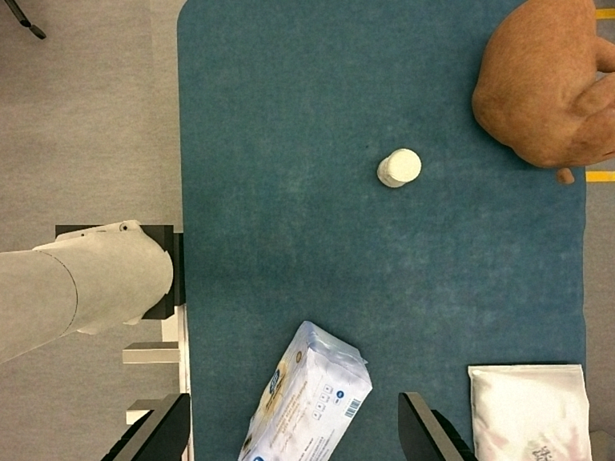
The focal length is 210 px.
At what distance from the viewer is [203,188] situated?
393 millimetres

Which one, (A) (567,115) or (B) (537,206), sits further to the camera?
(B) (537,206)

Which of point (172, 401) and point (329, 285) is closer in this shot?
point (172, 401)

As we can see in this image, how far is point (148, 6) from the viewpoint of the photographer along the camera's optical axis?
113.7cm

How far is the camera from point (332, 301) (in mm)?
388

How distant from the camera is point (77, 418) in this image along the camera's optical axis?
1202mm

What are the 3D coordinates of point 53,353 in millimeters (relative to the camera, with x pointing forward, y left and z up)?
(1199, 1447, -700)

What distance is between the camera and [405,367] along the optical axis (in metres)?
0.385

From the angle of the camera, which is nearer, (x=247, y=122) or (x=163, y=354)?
(x=247, y=122)

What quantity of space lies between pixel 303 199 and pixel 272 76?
23.1cm

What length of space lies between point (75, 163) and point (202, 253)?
4.603ft

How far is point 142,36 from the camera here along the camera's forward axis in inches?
44.97

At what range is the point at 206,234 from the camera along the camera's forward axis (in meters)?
0.394

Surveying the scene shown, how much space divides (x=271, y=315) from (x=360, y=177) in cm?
30.4

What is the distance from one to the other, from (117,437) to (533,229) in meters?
2.060

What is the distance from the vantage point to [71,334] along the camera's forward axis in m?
1.192

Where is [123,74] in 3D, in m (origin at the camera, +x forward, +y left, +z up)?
(1.150, 1.004, 0.855)

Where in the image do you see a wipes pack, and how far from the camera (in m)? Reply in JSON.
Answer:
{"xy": [321, 404], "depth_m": 0.292}
